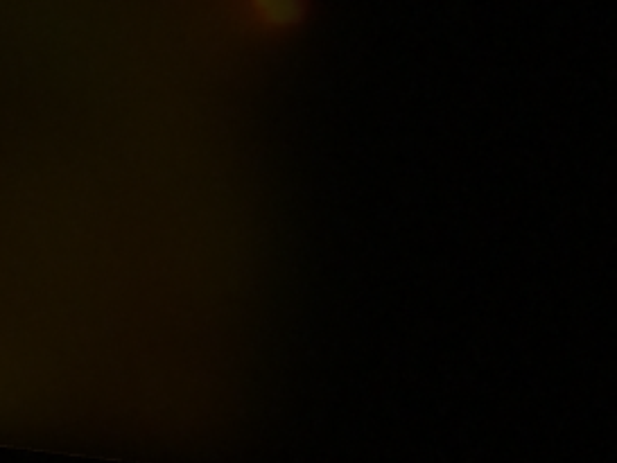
Checking: how far is point (35,184) from my camera right now? No need to be exact. -> The depth of point (35,184) is 0.80 metres.
I'd like the distance from the camera to point (3,263). No need to be exact. -> Relative to the camera, point (3,263) sits at a depth of 0.82 metres.
Depth reading at point (37,330)? No need to be exact. -> Along the camera's viewing axis, point (37,330) is 0.83 metres out.
I'm wondering how far point (414,175) is from point (597,430). No need to be exact. -> The straight-line distance between point (597,430) and point (414,175) is 0.24 metres.
Please tell me the depth of point (414,175) as seen from the camera. No need to be exact. -> Point (414,175) appears at a camera distance of 0.76 metres.
How far away does point (581,317) sit from the point where this was shot? No need to be exact. -> The distance between the camera and point (581,317) comes out to 0.77 metres.
Distance of point (396,263) from camera < 0.5 metres? Write 1 for yes and 0 for no. -> 0
